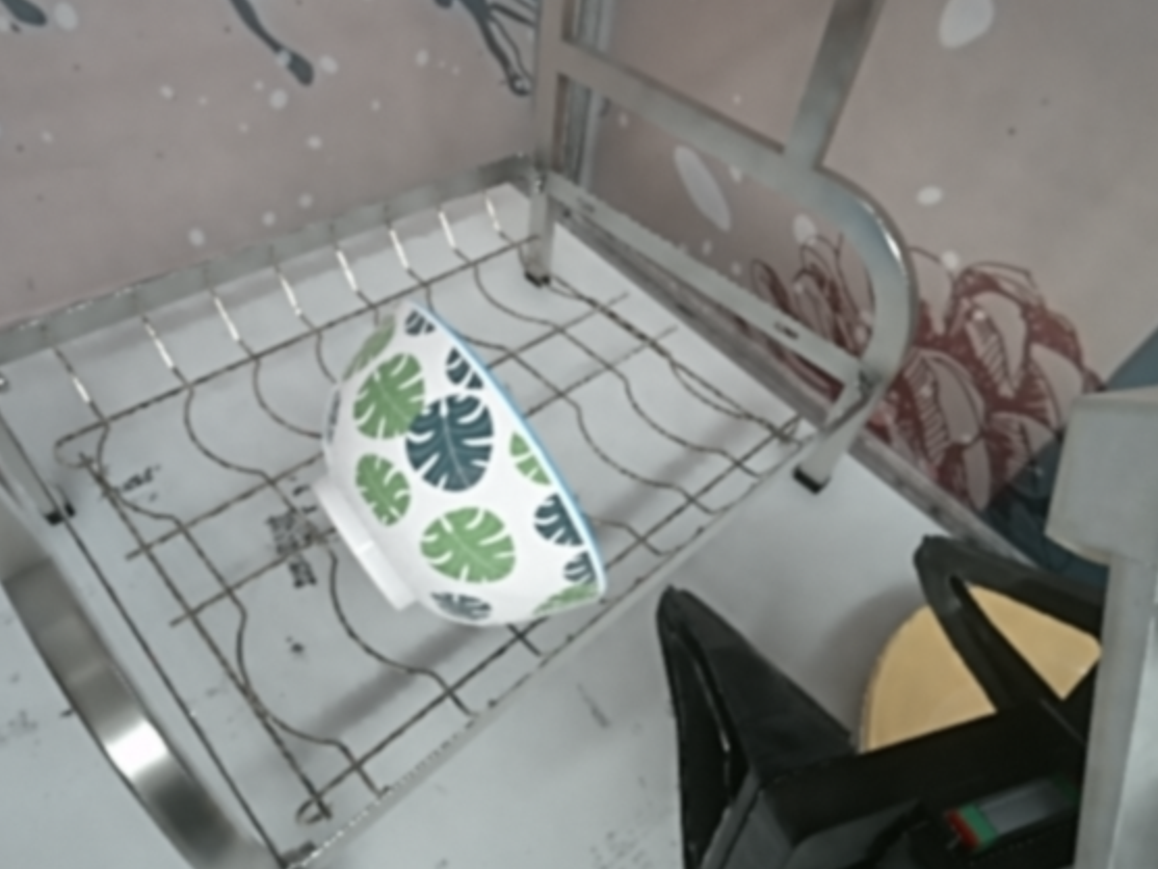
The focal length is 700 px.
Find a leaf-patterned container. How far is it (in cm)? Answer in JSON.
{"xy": [441, 425], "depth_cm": 18.9}
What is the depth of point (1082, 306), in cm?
34.8
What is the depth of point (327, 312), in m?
0.442
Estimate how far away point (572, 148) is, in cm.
58.6
